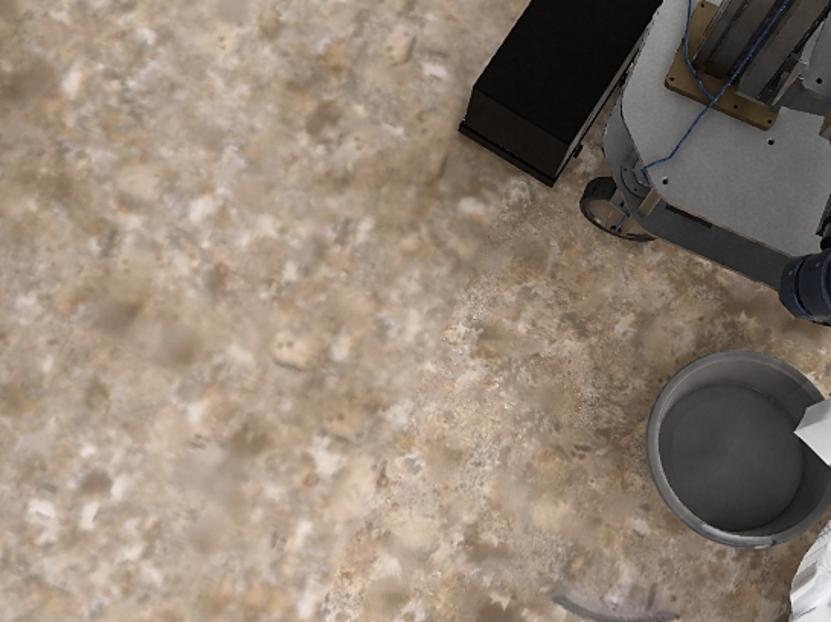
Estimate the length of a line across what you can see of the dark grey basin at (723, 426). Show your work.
True size ≈ 35.5 cm
Edges: (720, 350), (758, 548)
Size in the image = √((758 - 720)² + (548 - 350)²) = 202 px
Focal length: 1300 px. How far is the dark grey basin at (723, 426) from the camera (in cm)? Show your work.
Distance from the camera = focal length · true size / size in the image = 1300 · 35.5 / 202 = 228.5 cm
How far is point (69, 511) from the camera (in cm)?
226.0
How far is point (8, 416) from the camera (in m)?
2.29
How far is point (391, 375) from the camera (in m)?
2.38
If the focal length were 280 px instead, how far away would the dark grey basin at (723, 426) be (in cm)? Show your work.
Distance from the camera = focal length · true size / size in the image = 280 · 35.5 / 202 = 49.2 cm
